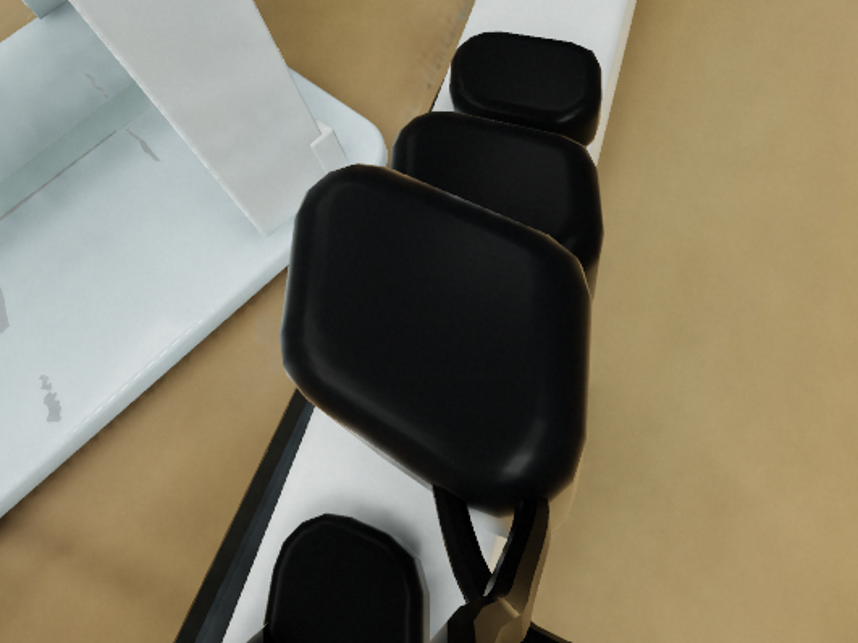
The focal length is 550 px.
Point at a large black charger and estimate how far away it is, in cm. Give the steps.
Location: (441, 312)
Edges: (286, 285), (588, 412)
Size in pixels = √((588 − 286)² + (412 − 285)²) = 328 px
Physical size ≈ 4.7 cm
Depth = focal length × physical size / size in pixels = 550 × 4.7 / 328 = 7.9 cm
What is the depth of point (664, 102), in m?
0.20
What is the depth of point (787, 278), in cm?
15.7
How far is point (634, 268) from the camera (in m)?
0.17
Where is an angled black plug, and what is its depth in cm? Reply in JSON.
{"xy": [333, 585], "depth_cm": 10.2}
